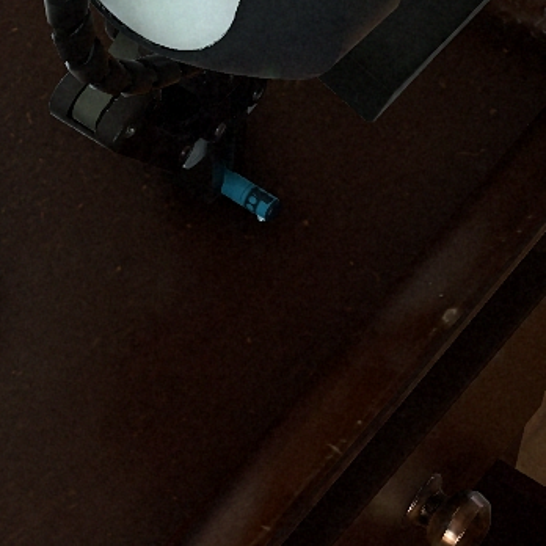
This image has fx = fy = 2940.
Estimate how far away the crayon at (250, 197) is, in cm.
99.6
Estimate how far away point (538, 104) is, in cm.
101.0
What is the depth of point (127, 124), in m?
0.887
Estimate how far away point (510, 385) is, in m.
1.036
